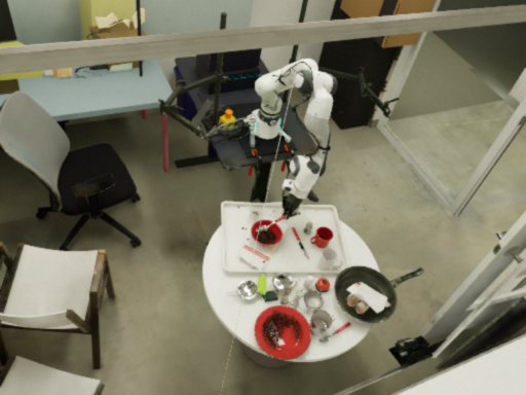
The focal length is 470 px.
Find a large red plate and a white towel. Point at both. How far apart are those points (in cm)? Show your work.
Large red plate: at (293, 351), depth ≈ 206.1 cm
White towel: at (370, 296), depth ≈ 220.4 cm
Gap in the image plane ≈ 42.4 cm
Depth gap = 220.4 − 206.1 = 14.3 cm
Total distance = √(gap in the image plane² + depth gap²) = √(42.4² + 14.3²) = 44.7 cm
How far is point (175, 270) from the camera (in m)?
3.101
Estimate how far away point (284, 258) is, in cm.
239.4
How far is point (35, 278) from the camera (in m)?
2.488
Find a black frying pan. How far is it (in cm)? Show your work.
Location: (384, 285)
Edges: (377, 322), (378, 271)
Apparent span = √((378 − 377)² + (322 − 271)²) = 51 px
True span ≈ 25.9 cm
Distance from the camera = focal length × true span ÷ apparent span = 470 × 25.9 ÷ 51 = 238.7 cm
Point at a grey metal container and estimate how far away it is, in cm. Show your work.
Location: (320, 325)
Edges: (313, 331), (327, 312)
Apparent span = √((327 − 313)² + (331 − 312)²) = 24 px
True span ≈ 10.8 cm
Distance from the camera = focal length × true span ÷ apparent span = 470 × 10.8 ÷ 24 = 211.5 cm
